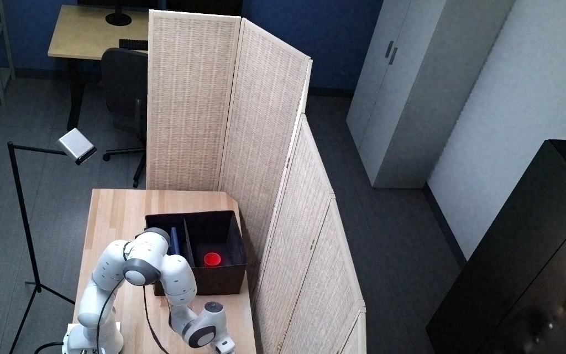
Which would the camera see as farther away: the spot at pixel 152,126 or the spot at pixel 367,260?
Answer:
the spot at pixel 367,260
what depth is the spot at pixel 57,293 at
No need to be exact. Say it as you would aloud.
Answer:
ten feet
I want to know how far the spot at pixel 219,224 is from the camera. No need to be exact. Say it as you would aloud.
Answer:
nine feet
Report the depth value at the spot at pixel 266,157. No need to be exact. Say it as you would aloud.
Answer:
nine feet
